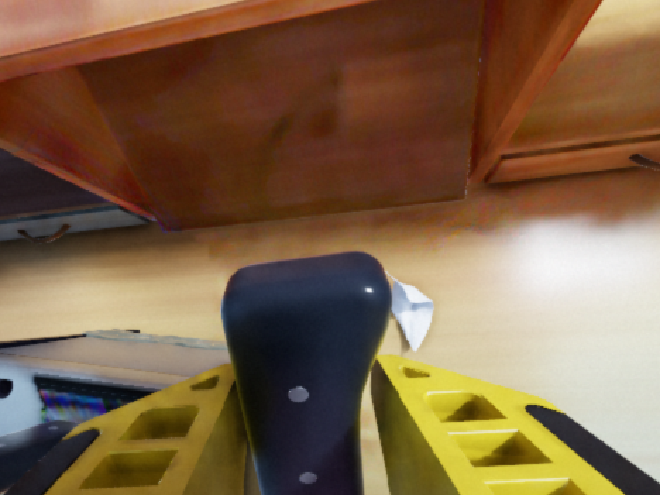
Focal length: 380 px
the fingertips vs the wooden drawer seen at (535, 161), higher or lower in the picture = Lower
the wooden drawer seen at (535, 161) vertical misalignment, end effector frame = Down 0.018 meters
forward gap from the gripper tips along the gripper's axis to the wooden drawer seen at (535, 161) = 0.261 meters
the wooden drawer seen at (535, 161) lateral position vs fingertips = Right 0.212 meters
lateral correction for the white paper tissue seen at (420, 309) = Right
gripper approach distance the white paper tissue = 0.225 meters
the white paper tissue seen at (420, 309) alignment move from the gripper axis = Right 0.121 meters / down 0.153 meters
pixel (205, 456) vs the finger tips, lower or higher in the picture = Lower
